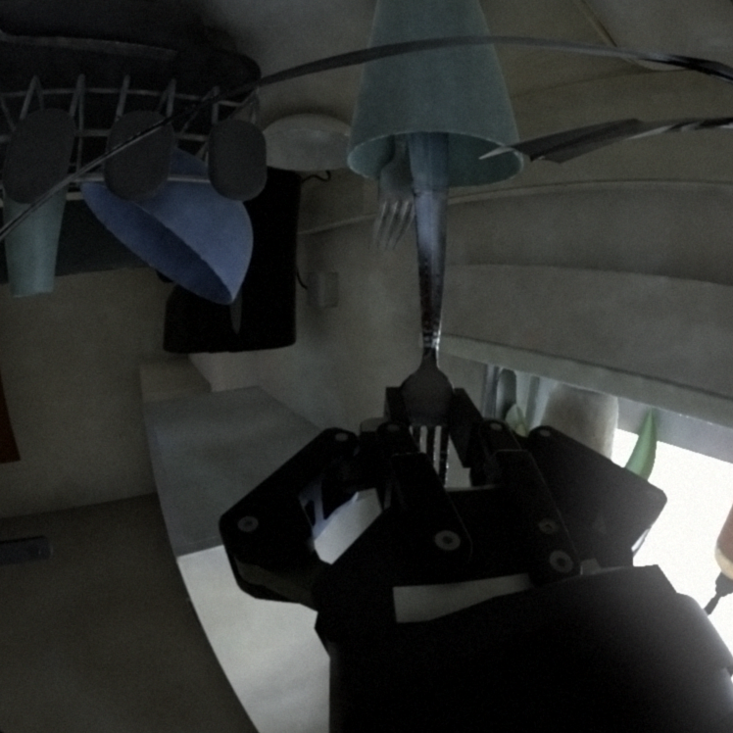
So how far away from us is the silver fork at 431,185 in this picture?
141 mm
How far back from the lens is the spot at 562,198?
271 mm
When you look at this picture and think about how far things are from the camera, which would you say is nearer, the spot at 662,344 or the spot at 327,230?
The spot at 662,344
